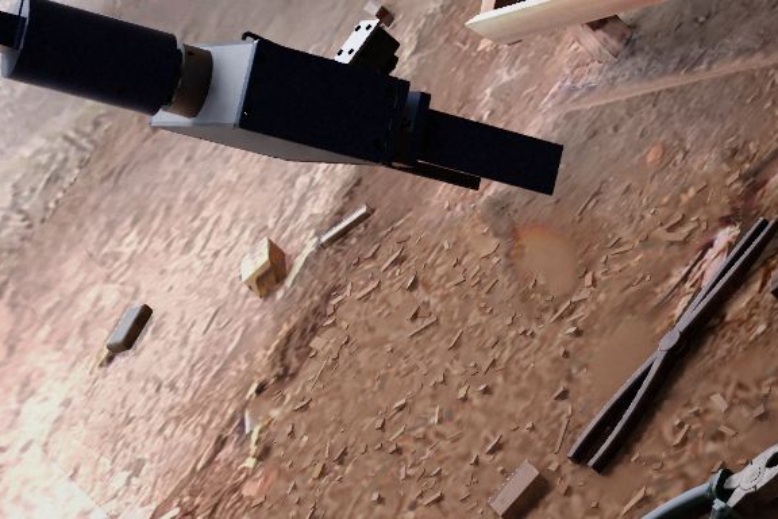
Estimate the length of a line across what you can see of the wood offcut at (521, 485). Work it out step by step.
True size ≈ 3.3 cm
Opposite edges: (497, 513), (537, 469)
Apparent size = sqrt((537 - 497)^2 + (513 - 469)^2) = 59 px
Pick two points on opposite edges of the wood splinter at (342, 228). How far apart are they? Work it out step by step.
True size ≈ 4.8 cm
Opposite edges: (320, 245), (370, 208)
Apparent size = sqrt((370 - 320)^2 + (245 - 208)^2) = 62 px
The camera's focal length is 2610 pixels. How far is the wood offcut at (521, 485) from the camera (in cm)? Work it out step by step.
Depth = focal length * true size / apparent size = 2610 * 3.3 / 59 = 146.0 cm
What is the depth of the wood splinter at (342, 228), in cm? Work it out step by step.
Depth = focal length * true size / apparent size = 2610 * 4.8 / 62 = 202.1 cm
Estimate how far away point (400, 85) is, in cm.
129.1
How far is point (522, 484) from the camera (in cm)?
147.1
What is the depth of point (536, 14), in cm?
165.7
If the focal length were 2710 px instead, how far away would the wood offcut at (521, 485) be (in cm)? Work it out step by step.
Depth = focal length * true size / apparent size = 2710 * 3.3 / 59 = 151.6 cm
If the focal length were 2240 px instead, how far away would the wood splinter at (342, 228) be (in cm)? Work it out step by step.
Depth = focal length * true size / apparent size = 2240 * 4.8 / 62 = 173.4 cm
